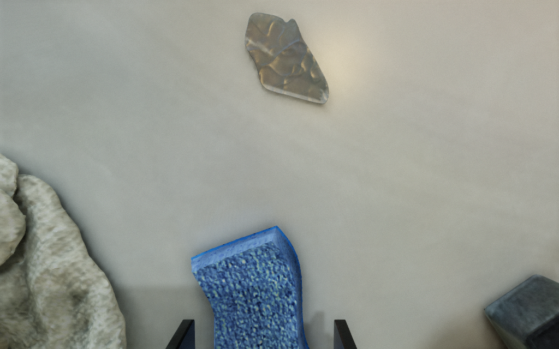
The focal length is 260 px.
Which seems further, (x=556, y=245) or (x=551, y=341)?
(x=556, y=245)

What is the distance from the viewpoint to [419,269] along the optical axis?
18.7 cm

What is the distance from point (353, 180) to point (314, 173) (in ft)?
0.093

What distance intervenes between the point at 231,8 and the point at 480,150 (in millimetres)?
200

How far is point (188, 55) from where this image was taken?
174mm

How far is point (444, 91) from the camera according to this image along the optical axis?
0.179m

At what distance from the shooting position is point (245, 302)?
0.555 feet

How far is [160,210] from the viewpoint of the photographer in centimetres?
18.1

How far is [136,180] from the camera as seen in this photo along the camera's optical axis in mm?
179

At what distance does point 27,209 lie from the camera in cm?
16.2

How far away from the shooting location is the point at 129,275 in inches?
7.22

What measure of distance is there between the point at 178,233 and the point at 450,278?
0.658ft

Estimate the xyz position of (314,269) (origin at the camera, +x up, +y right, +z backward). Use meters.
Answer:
(-0.069, 0.025, -0.186)

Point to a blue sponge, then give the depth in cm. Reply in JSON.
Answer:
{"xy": [237, 270], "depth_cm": 16.5}

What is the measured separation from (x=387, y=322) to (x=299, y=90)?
0.592 feet

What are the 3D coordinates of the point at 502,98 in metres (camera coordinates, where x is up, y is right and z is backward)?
(0.053, 0.157, -0.180)

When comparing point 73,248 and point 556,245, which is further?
point 556,245
